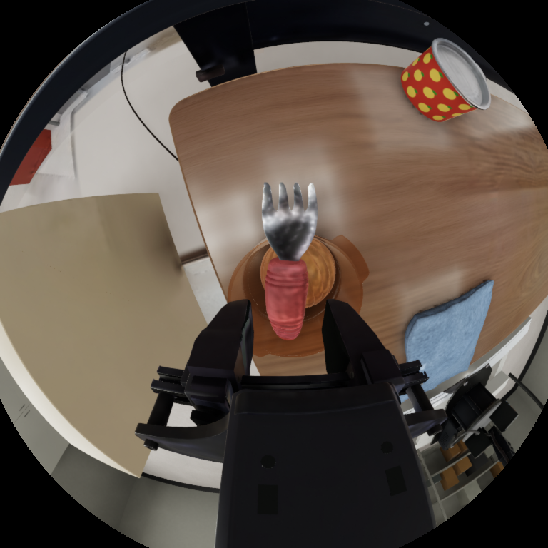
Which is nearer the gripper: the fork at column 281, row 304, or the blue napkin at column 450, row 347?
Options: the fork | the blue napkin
the fork
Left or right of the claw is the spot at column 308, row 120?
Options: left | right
right
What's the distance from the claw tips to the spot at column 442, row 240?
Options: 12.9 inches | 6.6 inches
6.6 inches
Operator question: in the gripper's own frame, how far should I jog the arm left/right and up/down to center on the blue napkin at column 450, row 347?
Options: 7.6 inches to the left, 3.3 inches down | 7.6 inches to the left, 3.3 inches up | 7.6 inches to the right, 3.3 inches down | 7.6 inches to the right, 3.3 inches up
7.6 inches to the right, 3.3 inches down
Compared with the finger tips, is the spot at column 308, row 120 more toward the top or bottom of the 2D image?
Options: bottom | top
top
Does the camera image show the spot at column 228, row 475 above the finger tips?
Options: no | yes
no
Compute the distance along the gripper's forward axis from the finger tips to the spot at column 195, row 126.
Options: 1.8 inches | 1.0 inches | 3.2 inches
3.2 inches
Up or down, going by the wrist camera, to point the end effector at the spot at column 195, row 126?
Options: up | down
up
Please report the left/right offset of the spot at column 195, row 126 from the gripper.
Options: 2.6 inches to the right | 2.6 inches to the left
2.6 inches to the left
